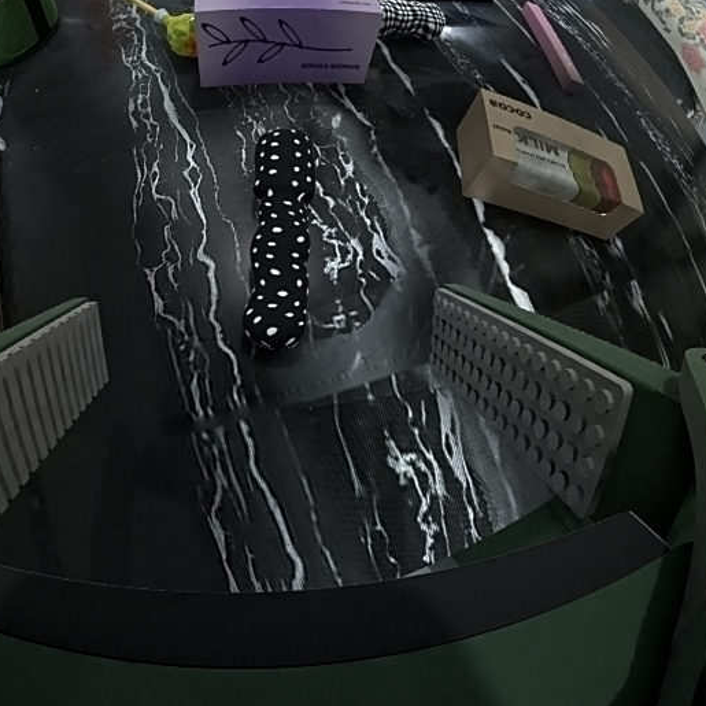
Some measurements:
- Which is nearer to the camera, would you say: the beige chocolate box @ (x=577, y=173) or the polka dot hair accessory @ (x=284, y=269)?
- the polka dot hair accessory
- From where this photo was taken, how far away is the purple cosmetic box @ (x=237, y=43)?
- 15.6 centimetres
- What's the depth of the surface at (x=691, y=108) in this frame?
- 39.5 centimetres
